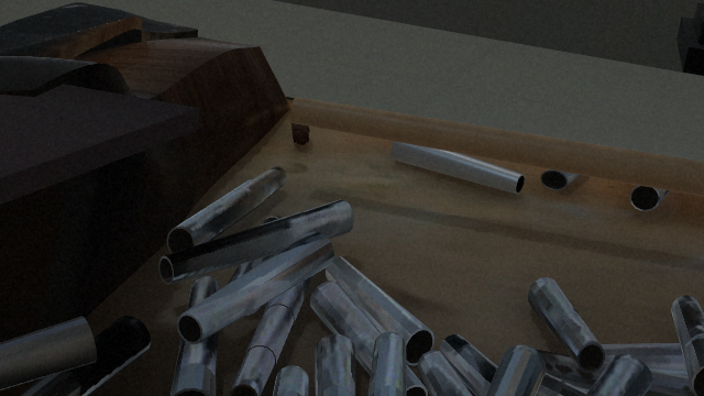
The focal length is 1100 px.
Question: From this vantage point, how far off is the silver metal tube located at (177, 237)? Reply in plain English.
Answer: In camera coordinates, the silver metal tube located at (177, 237) has a depth of 26.0 cm.

Question: Need depth of the spot at (39, 157) from the camera. Reply in plain English.
Answer: The z-distance from the camera to the spot at (39, 157) is 16.1 cm.

Question: For the spot at (373, 386) and the spot at (39, 173), whose distance to the camera is larger? Reply in plain English.
Answer: Checking the spot at (373, 386) against the spot at (39, 173), the farther from the camera turns out to be the spot at (373, 386).

Question: From the camera, how far is the spot at (18, 373)? Reply in plain English.
Answer: The camera sees the spot at (18, 373) at a depth of 18.4 cm.

Question: Roughly how far is the silver metal tube located at (177, 237) from the spot at (373, 386) in the actual scene? Reply in plain English.
Answer: As the crow flies, the silver metal tube located at (177, 237) to the spot at (373, 386) is 8.3 cm.

Question: between the spot at (157, 211) and the spot at (74, 294) which is further from camera
Reply in plain English.
Answer: Of the spot at (157, 211) and the spot at (74, 294), the one with the larger depth is the spot at (157, 211).

Question: Distance of the spot at (345, 270) from the lens? Reply in plain English.
Answer: The spot at (345, 270) appears at a camera distance of 24.8 cm.

